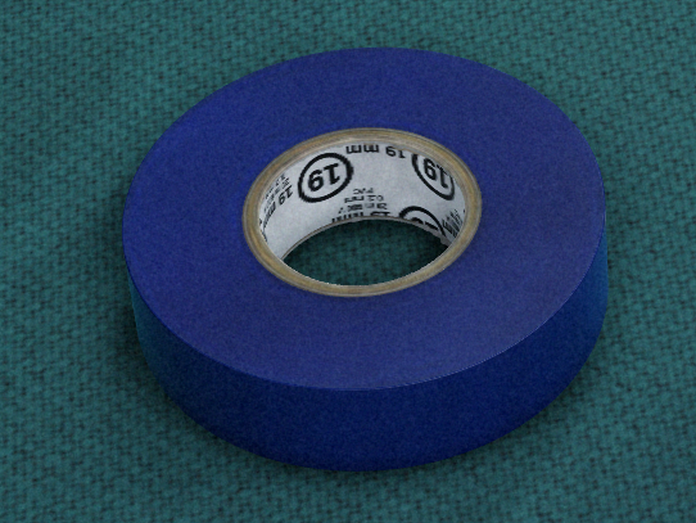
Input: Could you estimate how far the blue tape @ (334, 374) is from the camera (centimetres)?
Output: 52.1 cm
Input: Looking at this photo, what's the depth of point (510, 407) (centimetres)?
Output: 53.1 cm
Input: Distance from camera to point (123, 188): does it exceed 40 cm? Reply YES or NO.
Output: YES
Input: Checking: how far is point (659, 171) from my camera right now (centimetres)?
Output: 57.3 cm
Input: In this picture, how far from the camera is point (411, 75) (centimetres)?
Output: 56.5 cm
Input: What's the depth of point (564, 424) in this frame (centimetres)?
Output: 53.6 cm
